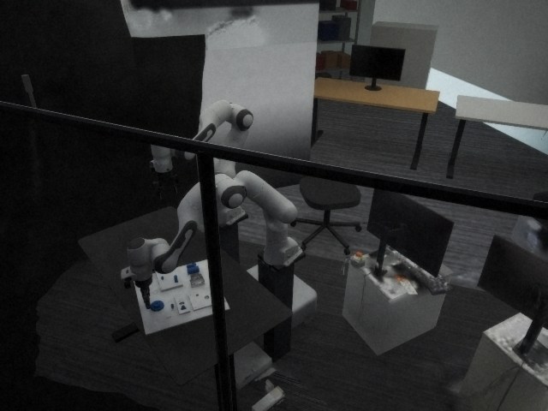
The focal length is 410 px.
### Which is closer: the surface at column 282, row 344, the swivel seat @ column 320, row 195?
surface at column 282, row 344

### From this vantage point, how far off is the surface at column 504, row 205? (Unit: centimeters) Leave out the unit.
47

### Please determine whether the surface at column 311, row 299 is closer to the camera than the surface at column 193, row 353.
No.

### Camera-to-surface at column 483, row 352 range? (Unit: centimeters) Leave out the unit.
213

